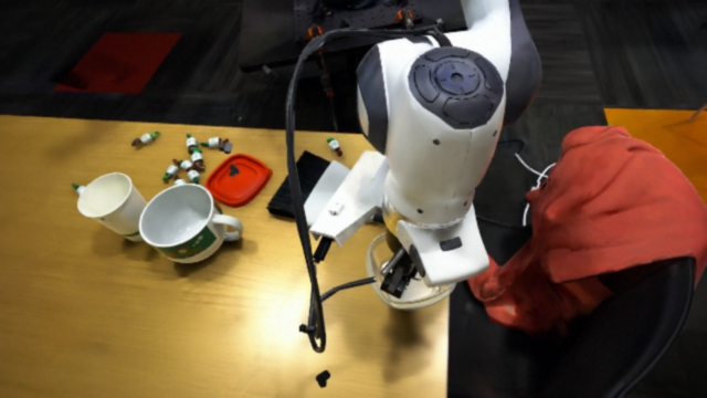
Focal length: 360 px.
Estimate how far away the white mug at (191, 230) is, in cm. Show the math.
Physical size ≈ 13.5 cm
Opposite edges: (156, 195), (214, 252)
Apparent size = sqrt((214 - 156)^2 + (252 - 195)^2) = 81 px
Distance = focal length * physical size / apparent size = 360 * 13.5 / 81 = 60.0 cm
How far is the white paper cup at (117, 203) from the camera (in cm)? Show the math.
Physical size ≈ 8.4 cm
Opposite edges: (106, 226), (130, 180)
Apparent size = sqrt((130 - 106)^2 + (226 - 180)^2) = 52 px
Distance = focal length * physical size / apparent size = 360 * 8.4 / 52 = 58.2 cm
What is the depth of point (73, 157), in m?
0.808
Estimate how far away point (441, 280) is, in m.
0.334
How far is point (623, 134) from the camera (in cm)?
57.4
